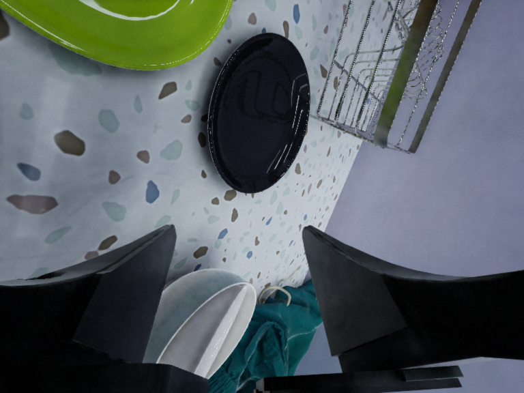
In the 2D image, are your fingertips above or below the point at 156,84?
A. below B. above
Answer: A
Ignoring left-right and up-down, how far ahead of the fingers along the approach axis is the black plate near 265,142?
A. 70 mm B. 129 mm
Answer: B
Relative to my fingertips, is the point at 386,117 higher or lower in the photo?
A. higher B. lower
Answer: A
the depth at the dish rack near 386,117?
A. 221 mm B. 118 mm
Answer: A
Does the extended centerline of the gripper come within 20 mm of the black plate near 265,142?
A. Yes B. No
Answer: B
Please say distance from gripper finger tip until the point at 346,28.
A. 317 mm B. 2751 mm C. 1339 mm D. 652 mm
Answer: A
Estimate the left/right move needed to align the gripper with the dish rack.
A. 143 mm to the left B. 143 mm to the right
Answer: B
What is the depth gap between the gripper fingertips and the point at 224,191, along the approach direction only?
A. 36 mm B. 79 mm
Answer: B
